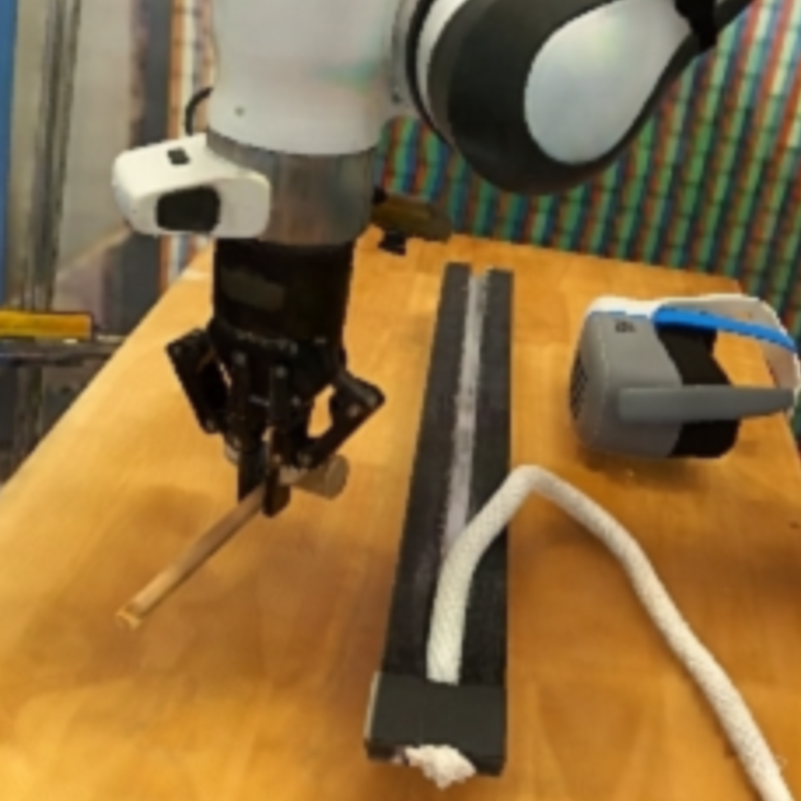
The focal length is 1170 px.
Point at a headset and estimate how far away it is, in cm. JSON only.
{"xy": [645, 348], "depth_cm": 92.5}
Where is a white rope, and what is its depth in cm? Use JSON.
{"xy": [445, 627], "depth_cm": 62.8}
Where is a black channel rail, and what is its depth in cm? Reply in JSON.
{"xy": [477, 725], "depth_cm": 58.3}
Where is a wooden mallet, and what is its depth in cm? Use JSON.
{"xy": [225, 526], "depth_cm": 66.6}
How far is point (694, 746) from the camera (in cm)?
67.2
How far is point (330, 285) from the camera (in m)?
0.611
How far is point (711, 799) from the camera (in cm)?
63.7
